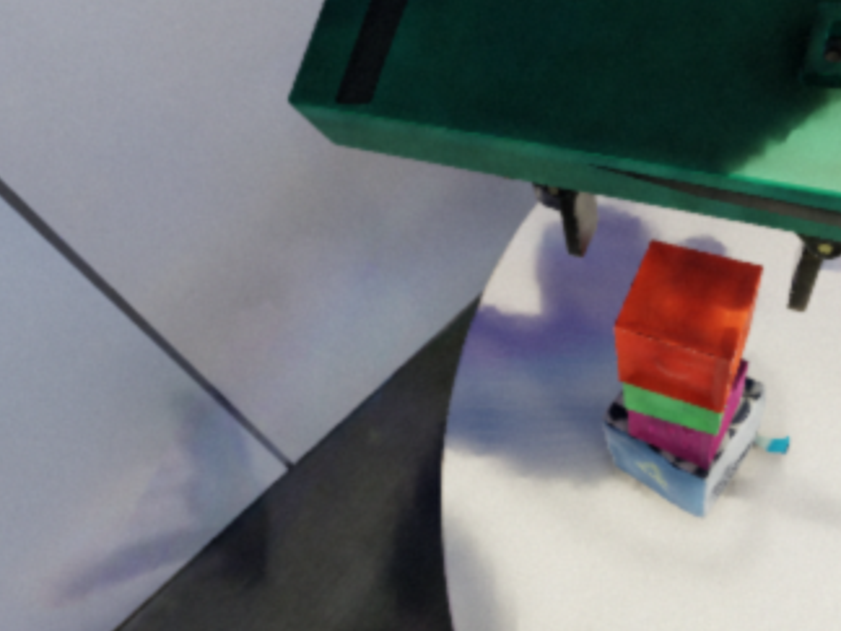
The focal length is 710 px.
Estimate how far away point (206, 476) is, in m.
1.251
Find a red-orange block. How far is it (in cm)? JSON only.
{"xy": [678, 351], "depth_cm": 32.3}
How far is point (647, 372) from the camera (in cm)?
35.2
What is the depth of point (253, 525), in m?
1.369
